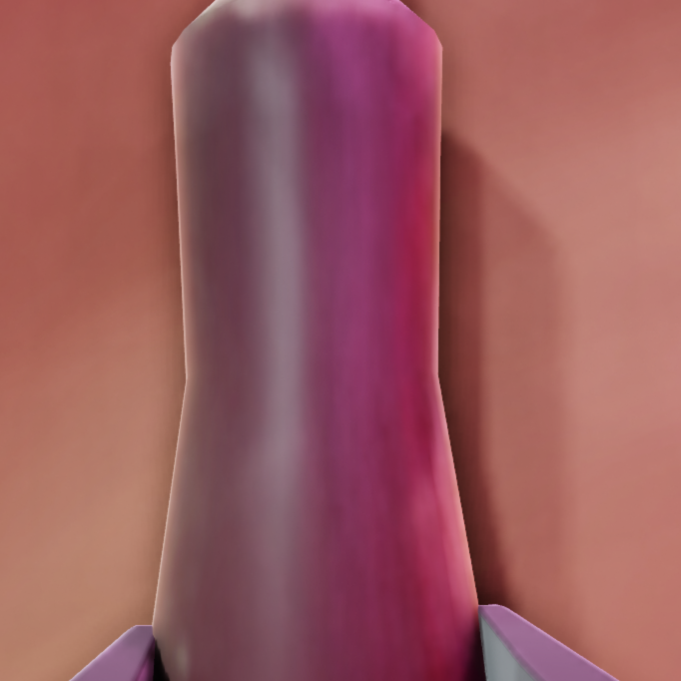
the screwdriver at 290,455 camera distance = 3.4 inches
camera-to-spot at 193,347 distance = 3.8 inches
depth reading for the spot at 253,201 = 3.6 inches
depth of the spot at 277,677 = 3.2 inches
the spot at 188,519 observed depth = 3.5 inches
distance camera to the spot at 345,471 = 3.4 inches
